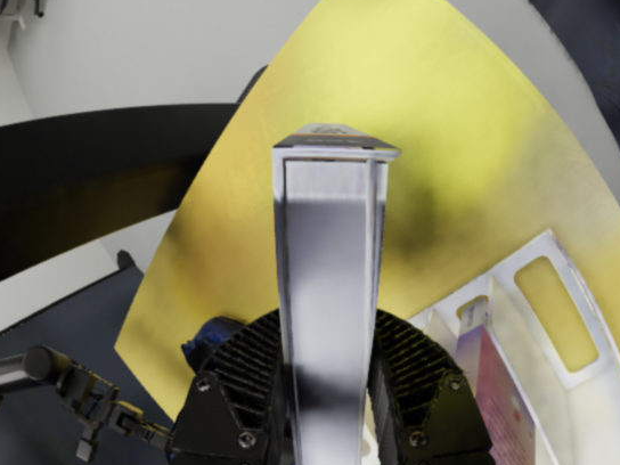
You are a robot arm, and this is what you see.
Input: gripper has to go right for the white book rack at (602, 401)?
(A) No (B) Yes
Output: B
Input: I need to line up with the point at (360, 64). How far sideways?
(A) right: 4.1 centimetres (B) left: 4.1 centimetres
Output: A
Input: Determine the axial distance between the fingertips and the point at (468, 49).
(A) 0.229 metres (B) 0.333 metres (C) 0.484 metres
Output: A
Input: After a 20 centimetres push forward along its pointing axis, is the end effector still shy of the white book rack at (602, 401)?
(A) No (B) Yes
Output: A
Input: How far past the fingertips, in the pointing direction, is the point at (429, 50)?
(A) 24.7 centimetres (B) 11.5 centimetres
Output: A
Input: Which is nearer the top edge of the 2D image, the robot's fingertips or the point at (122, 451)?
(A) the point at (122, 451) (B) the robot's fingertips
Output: B
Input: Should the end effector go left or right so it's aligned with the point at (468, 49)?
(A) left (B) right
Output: B
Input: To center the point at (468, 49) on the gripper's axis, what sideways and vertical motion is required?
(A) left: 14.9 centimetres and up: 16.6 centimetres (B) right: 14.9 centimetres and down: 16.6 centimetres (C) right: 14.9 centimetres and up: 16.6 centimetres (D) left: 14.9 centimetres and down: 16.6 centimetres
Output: C
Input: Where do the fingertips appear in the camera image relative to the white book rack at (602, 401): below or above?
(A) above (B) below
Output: A
